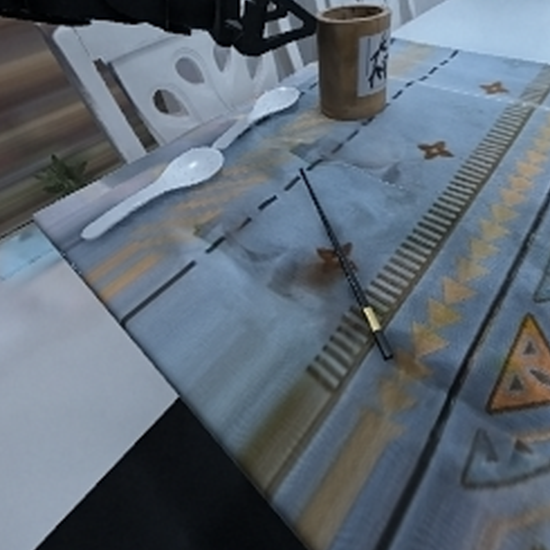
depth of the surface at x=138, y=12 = 0.300 metres.
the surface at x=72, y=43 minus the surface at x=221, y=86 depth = -0.136 metres.
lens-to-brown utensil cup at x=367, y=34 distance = 0.353 metres.
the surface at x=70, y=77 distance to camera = 0.422 metres.
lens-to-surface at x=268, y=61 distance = 0.571 metres.
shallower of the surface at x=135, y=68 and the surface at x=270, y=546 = The surface at x=135, y=68.
